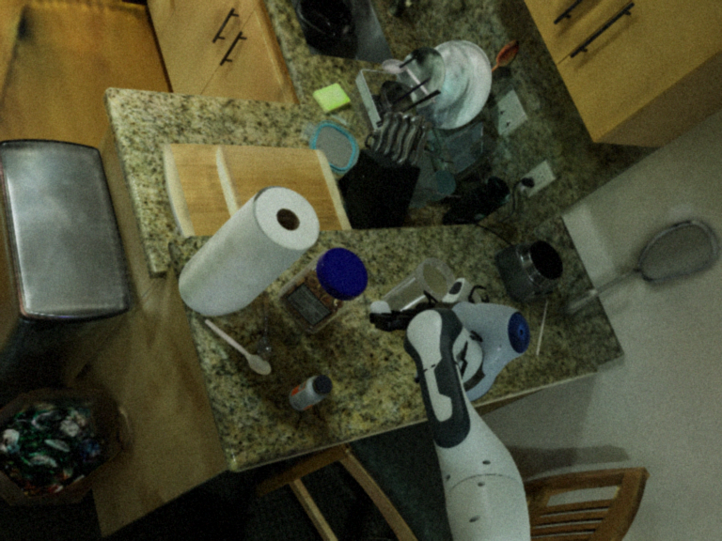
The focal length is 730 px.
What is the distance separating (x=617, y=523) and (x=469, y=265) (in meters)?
0.755

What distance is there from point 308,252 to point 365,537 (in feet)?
4.325

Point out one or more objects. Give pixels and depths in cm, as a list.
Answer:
- container [314,301]: 153.7 cm
- knife block [365,195]: 191.3 cm
- white bottle [301,394]: 147.4 cm
- white paper towel roll [269,238]: 131.0 cm

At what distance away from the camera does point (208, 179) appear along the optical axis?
69.63 inches

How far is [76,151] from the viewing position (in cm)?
185.3

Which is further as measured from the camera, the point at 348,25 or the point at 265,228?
the point at 348,25

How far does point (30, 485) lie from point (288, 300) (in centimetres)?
90.1

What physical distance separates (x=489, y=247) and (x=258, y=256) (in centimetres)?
94.5

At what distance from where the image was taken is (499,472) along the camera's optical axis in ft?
3.241

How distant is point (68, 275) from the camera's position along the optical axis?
66.76 inches

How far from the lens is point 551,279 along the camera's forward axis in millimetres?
2010

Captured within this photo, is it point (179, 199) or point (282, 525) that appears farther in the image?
point (282, 525)

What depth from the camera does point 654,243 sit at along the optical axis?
195.4 cm

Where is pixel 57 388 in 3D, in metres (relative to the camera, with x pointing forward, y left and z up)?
(1.868, 0.777, -0.303)

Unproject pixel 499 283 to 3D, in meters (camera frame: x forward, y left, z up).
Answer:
(2.060, -0.392, -0.036)

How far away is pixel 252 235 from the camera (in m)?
1.319

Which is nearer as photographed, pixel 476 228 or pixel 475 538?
pixel 475 538

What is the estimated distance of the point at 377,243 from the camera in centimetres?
185.9
